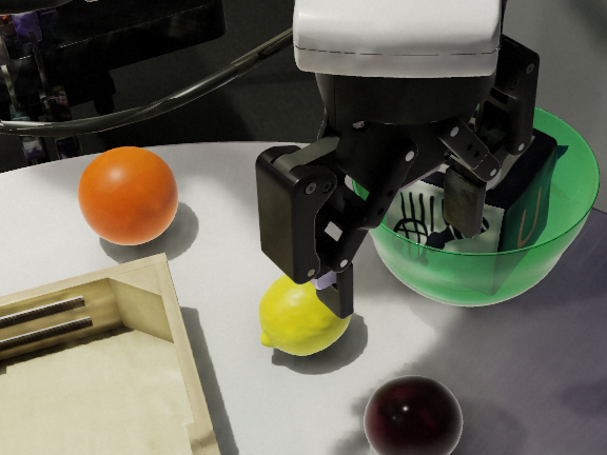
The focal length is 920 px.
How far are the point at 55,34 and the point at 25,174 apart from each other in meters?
0.16

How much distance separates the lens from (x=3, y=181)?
0.73 meters

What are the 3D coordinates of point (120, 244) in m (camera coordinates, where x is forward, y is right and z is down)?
(0.670, -0.134, 0.013)

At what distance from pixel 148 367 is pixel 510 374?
226mm

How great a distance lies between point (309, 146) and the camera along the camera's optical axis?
1.238 ft

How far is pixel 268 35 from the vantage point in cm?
222.6

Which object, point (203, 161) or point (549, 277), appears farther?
point (203, 161)

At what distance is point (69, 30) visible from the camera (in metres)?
0.83

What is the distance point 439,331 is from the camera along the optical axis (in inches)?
23.28

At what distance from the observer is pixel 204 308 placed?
620mm

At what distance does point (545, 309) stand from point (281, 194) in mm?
291

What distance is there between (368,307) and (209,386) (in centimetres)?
11.8

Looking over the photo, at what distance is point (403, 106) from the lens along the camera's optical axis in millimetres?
351

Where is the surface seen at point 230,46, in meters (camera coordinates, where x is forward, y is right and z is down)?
(2.203, -0.176, -0.435)

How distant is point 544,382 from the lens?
55.7cm

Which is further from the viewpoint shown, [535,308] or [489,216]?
[535,308]

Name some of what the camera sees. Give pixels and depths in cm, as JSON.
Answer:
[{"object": "orange fruit", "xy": [119, 208], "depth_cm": 62.0}, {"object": "dark purple fruit", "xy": [428, 418], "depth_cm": 49.0}]

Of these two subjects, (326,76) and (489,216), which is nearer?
(326,76)
